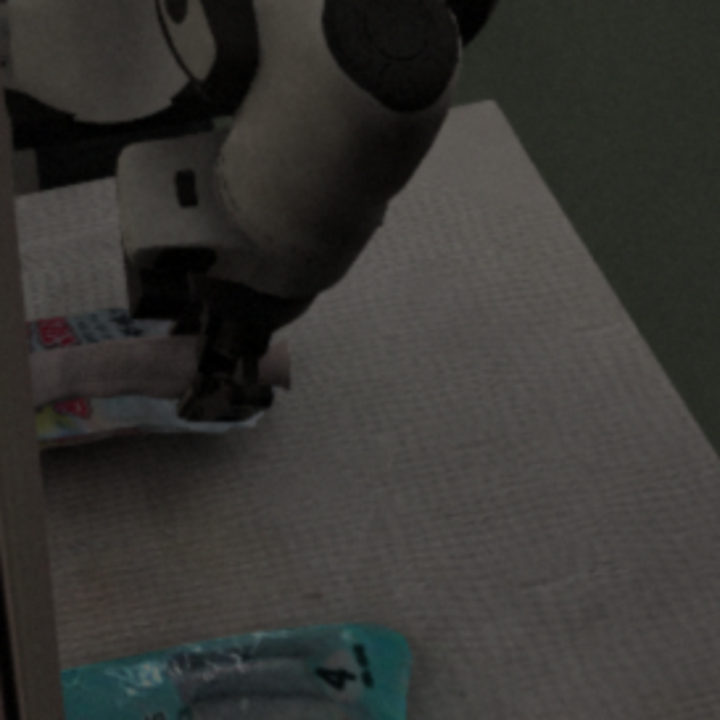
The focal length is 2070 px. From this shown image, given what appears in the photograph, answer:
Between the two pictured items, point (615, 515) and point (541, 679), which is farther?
point (615, 515)

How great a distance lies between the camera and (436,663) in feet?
4.17

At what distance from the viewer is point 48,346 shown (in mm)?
1345

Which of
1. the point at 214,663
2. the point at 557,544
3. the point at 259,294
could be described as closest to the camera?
the point at 259,294

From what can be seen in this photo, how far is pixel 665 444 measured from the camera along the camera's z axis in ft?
4.61

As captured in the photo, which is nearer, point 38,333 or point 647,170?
point 38,333

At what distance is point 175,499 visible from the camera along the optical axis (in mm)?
1349

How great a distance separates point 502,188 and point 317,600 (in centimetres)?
41.4

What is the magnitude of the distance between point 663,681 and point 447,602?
0.14 m

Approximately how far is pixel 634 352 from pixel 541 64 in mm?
1345

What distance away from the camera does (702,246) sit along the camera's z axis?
99.32 inches

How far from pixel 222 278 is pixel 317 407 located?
14.49 inches

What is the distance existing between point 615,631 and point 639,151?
1426 mm

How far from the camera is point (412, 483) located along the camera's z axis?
136.8 cm

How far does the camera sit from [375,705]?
3.998ft

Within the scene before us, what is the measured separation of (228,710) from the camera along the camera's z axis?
1.21 m

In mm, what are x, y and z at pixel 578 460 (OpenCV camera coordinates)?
(147, 67, 1390)

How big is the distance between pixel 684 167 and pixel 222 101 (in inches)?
66.59

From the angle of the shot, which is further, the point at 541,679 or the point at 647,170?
the point at 647,170

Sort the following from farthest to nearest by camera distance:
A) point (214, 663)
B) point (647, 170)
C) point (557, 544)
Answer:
point (647, 170) → point (557, 544) → point (214, 663)

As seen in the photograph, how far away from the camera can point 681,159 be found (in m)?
2.63

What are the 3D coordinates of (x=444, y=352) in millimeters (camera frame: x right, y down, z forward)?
(59, -6, 1452)

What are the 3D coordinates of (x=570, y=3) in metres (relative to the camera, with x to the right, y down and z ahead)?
(0.290, -0.489, 2.843)
